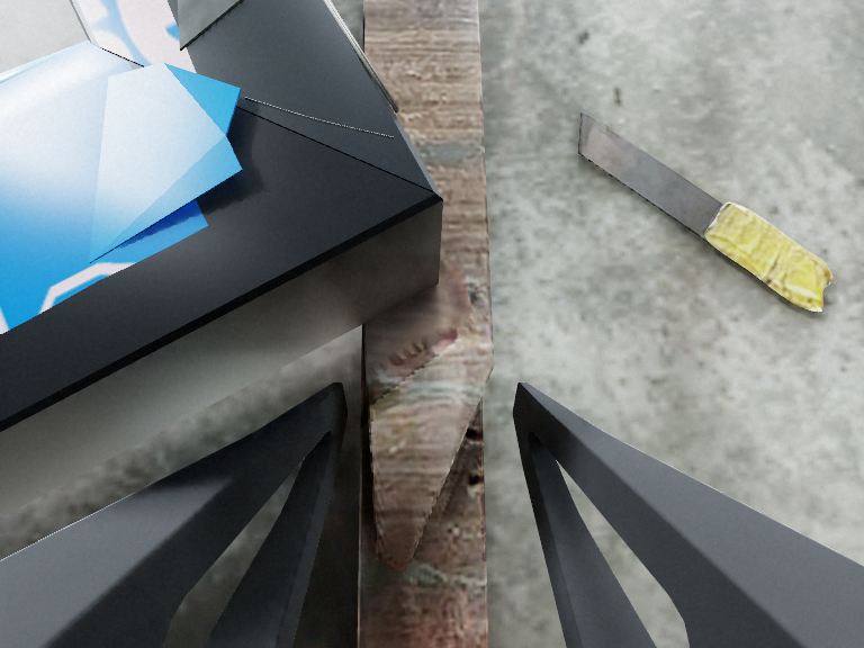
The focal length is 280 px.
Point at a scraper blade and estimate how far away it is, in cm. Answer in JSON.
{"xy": [799, 269], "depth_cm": 11.2}
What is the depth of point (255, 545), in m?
0.105
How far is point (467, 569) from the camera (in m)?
0.089
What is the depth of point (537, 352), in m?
0.112
